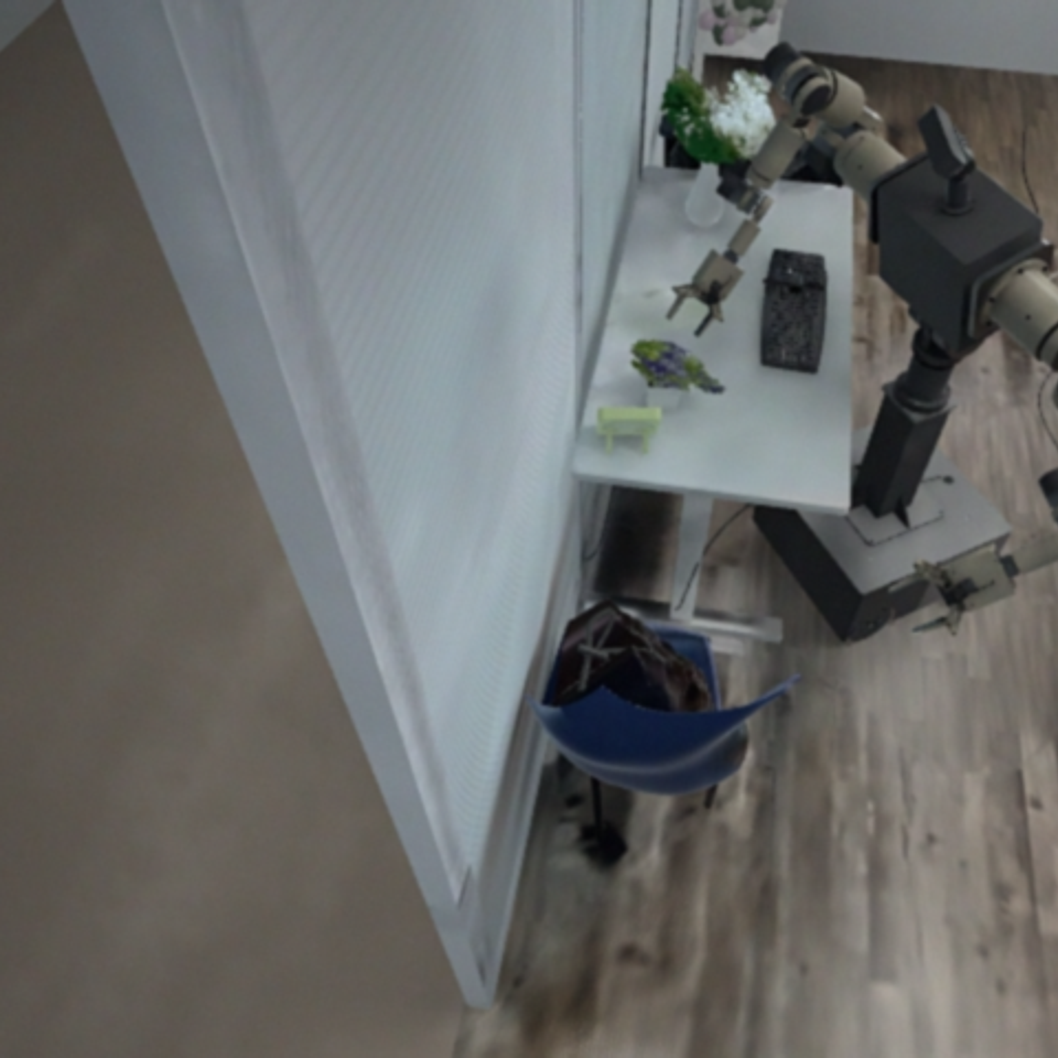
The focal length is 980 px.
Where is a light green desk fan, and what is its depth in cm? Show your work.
Position in the image: (635, 415)
Endpoints: (597, 430), (656, 430)
Size in the image = 656 − 597 = 59 px
Physical size ≈ 12.9 cm
Depth = focal length × physical size ÷ size in the image = 980 × 12.9 ÷ 59 = 214.3 cm
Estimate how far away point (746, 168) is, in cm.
210.7
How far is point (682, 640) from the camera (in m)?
2.382
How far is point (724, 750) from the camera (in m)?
1.965
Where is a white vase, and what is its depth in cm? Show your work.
Position in the image: (702, 195)
Endpoints: (697, 224), (718, 170)
Size in the image = √((718 − 697)² + (224 − 170)²) = 58 px
Physical size ≈ 14.6 cm
Depth = focal length × physical size ÷ size in the image = 980 × 14.6 ÷ 58 = 246.7 cm
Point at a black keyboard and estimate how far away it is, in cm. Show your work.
Position in the image: (803, 340)
Endpoints: (763, 309), (826, 313)
Size in the image = √((826 − 763)² + (313 − 309)²) = 63 px
Physical size ≈ 15.8 cm
Depth = focal length × physical size ÷ size in the image = 980 × 15.8 ÷ 63 = 245.8 cm
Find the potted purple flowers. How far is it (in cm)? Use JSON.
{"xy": [671, 375], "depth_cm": 217.3}
